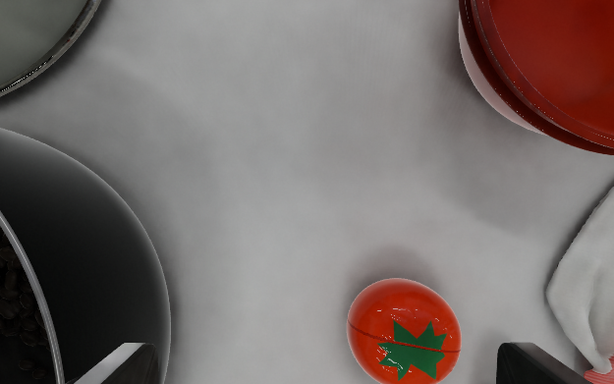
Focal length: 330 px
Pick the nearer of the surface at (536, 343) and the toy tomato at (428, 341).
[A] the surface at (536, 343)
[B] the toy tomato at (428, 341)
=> B
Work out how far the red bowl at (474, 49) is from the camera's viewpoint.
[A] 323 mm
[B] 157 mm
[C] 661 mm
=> B
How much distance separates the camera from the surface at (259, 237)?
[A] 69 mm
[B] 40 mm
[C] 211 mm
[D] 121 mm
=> C
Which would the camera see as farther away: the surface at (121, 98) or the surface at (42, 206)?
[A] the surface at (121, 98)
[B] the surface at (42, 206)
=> A
